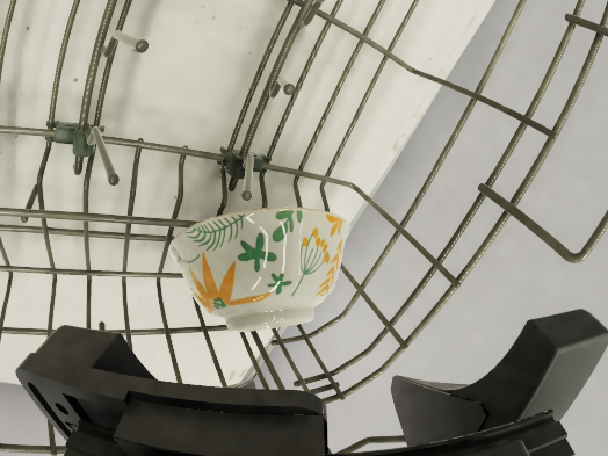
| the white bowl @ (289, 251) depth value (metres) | 0.16 |
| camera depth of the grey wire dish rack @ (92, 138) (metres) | 0.12 |
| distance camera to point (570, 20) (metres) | 0.10 |
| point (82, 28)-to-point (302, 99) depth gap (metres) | 0.10 |
